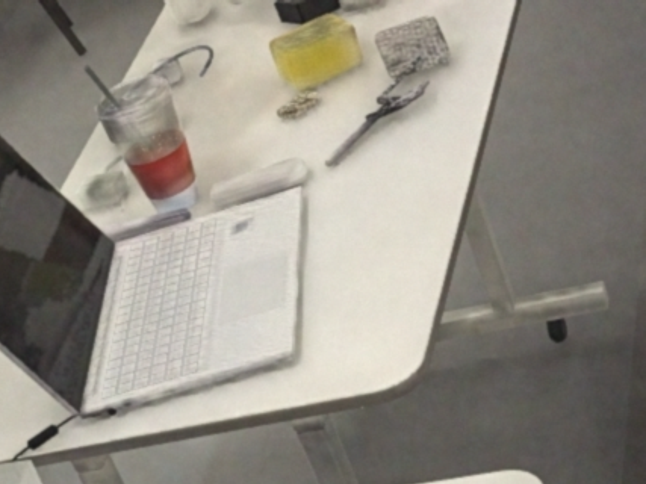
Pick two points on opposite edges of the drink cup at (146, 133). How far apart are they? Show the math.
Actual size: about 8.4 cm
Edges: (113, 142), (181, 125)
Size in pixels = sqrt((181 - 113)^2 + (142 - 125)^2) = 70 px
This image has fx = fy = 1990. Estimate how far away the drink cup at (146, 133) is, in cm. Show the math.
Depth = focal length * actual size / size in pixels = 1990 * 8.4 / 70 = 238.8 cm
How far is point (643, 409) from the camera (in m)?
2.943
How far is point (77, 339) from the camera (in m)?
2.188
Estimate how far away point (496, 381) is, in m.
3.139
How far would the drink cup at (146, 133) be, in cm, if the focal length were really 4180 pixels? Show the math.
Depth = focal length * actual size / size in pixels = 4180 * 8.4 / 70 = 501.6 cm
